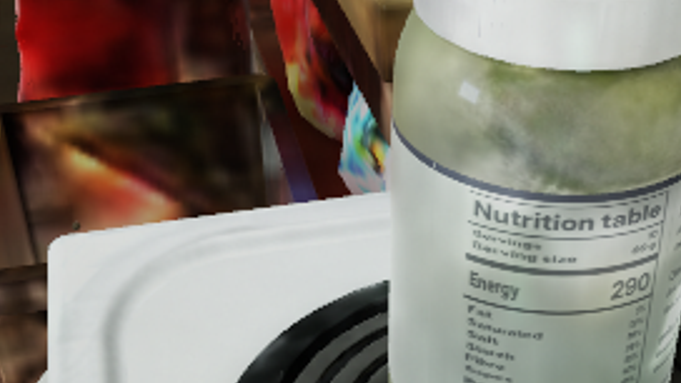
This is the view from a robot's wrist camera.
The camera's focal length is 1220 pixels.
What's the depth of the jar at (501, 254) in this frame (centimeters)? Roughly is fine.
30 cm

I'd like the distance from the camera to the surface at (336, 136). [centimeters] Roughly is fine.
132 cm

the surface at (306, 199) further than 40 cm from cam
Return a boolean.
true

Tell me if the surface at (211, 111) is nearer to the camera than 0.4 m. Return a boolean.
false

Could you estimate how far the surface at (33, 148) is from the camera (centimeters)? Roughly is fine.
87 cm

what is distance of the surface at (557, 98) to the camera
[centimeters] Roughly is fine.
28 cm

